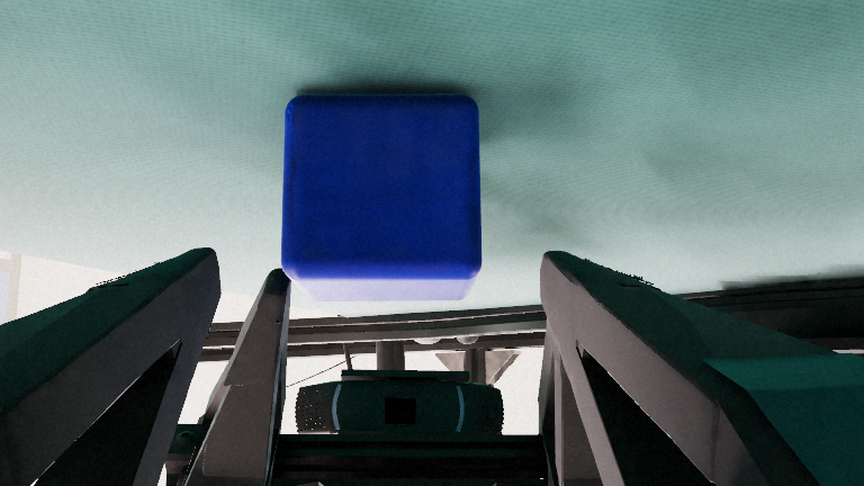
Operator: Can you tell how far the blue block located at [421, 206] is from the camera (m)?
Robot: approx. 0.165 m
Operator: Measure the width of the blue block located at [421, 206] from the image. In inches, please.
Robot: approx. 1.6 in
